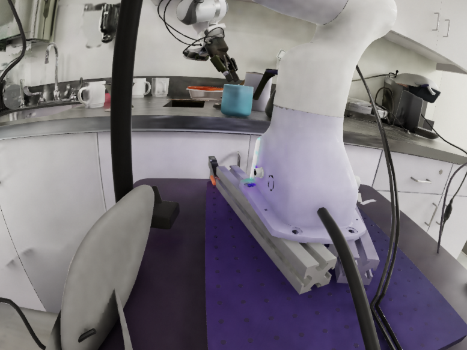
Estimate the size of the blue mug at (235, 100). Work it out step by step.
True size ≈ 8.3 cm
Endpoints: (221, 99), (252, 102)
Apparent size = √((252 − 221)² + (102 − 99)²) = 31 px
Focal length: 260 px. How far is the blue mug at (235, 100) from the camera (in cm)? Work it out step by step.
Distance = focal length × true size / apparent size = 260 × 8.3 / 31 = 69.6 cm
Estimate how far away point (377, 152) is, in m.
0.812
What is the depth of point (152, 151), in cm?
64.8
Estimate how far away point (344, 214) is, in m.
0.327
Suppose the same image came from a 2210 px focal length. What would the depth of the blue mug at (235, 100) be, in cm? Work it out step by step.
Distance = focal length × true size / apparent size = 2210 × 8.3 / 31 = 591.7 cm
